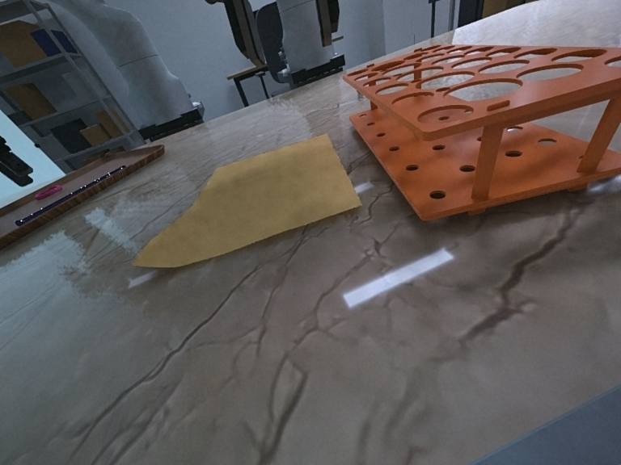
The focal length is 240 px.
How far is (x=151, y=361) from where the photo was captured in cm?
11.1

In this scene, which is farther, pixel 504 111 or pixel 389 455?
pixel 504 111

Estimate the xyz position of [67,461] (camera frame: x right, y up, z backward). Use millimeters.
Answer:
(-90, -85, -88)

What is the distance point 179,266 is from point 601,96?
22.1cm

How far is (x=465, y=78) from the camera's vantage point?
303 millimetres

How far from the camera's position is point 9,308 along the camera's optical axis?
0.179 metres

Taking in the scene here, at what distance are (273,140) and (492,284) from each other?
11.68 inches

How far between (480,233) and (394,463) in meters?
0.100

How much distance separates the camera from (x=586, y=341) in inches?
2.90

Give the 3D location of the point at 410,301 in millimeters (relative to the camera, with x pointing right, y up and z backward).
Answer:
(42, -29, -99)

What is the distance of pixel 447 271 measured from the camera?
0.105 meters

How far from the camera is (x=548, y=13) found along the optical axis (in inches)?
18.70

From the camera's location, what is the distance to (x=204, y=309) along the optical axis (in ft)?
0.414

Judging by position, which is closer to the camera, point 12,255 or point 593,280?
point 593,280

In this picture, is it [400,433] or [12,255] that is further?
[12,255]

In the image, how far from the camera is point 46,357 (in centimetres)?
13.1

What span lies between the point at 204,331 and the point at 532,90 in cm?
17.8
